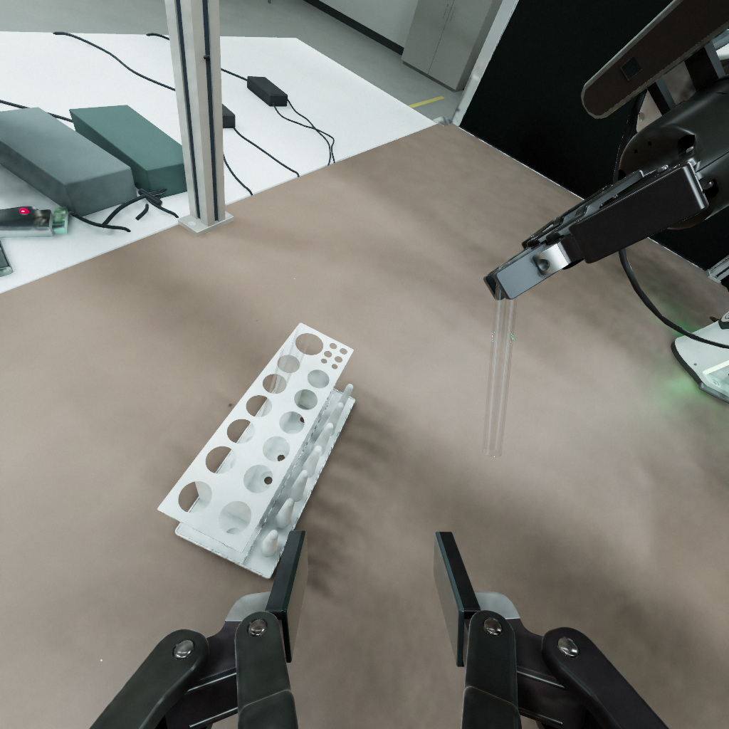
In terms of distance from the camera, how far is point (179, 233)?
1.830 feet

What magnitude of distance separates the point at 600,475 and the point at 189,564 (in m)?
0.567

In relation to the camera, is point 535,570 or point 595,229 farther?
point 535,570

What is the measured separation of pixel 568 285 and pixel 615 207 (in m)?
0.767

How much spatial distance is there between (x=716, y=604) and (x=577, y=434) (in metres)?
0.258

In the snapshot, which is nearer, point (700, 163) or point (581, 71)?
point (700, 163)

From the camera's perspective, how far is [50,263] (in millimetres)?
458

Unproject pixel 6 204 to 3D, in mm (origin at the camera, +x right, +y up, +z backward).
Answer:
(-518, 231, -493)

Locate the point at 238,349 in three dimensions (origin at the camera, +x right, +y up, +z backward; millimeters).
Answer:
(-172, 20, -464)

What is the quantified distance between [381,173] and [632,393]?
0.784 m

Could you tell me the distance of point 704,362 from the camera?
2.478 ft

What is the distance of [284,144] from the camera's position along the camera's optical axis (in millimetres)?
851

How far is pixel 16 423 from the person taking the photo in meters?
0.339

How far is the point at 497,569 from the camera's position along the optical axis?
39.6cm

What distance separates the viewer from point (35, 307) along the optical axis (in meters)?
0.414

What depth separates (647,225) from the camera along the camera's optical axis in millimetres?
191

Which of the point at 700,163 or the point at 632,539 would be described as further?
the point at 632,539
